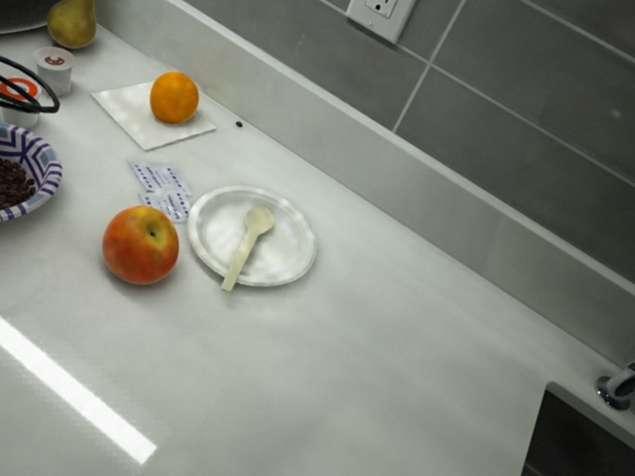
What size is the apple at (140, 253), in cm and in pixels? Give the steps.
Real span ~ 7.7 cm
Edges: (140, 205), (140, 283)
Span in the image = 283 - 205 = 78 px
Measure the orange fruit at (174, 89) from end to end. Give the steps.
Real span ~ 6.7 cm
Edges: (174, 71), (174, 124)
Span in the image = 124 - 71 = 53 px
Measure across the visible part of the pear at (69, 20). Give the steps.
Real span ~ 6.3 cm
Edges: (47, 20), (95, 20)
Span in the image = 95 - 47 = 48 px
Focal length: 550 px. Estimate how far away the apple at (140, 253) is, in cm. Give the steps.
Distance from the camera = focal length * real span / span in the image = 550 * 7.7 / 78 = 54.3 cm
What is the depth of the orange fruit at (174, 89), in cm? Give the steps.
Distance from the camera = focal length * real span / span in the image = 550 * 6.7 / 53 = 69.5 cm
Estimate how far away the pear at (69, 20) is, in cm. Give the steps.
Distance from the camera = focal length * real span / span in the image = 550 * 6.3 / 48 = 72.2 cm
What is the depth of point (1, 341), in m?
0.479
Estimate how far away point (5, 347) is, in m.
0.476
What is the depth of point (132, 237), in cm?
52.1
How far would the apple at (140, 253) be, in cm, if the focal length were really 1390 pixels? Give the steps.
Distance from the camera = focal length * real span / span in the image = 1390 * 7.7 / 78 = 137.2 cm
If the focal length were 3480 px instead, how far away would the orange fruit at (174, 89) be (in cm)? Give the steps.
Distance from the camera = focal length * real span / span in the image = 3480 * 6.7 / 53 = 439.9 cm
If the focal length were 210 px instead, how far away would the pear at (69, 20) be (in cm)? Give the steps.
Distance from the camera = focal length * real span / span in the image = 210 * 6.3 / 48 = 27.6 cm
